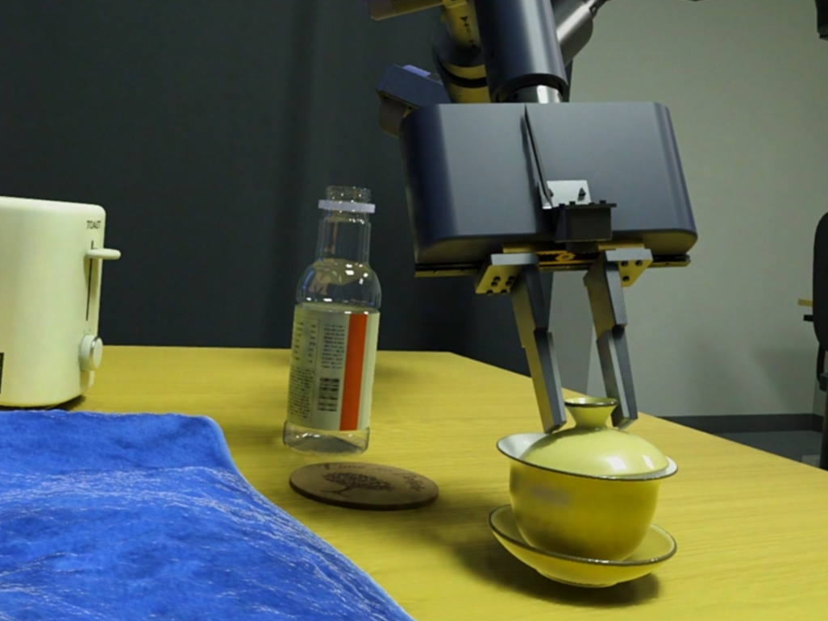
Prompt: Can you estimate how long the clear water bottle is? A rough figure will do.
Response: 0.19m.

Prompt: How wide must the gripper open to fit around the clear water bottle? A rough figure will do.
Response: 0.06m.

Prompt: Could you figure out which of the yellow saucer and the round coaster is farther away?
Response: The round coaster.

